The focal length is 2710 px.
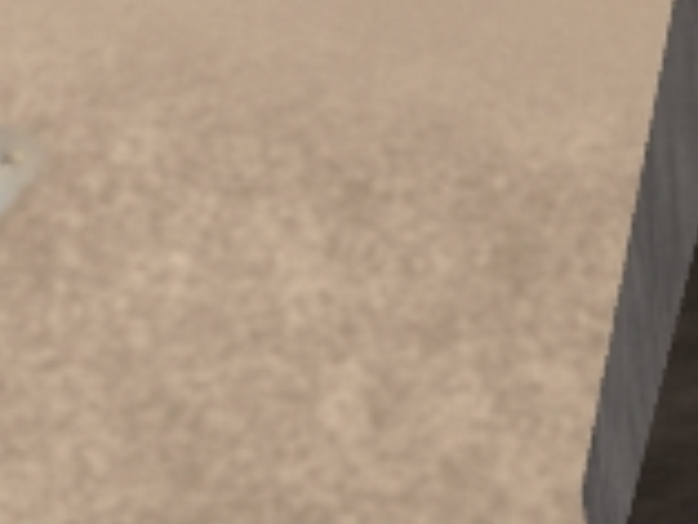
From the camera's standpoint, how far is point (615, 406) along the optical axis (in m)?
1.16

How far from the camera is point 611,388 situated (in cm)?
116.8

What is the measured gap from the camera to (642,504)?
44.85 inches

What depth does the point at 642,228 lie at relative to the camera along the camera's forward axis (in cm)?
100.9

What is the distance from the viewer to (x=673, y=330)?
3.128ft

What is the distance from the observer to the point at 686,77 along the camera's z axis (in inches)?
33.85
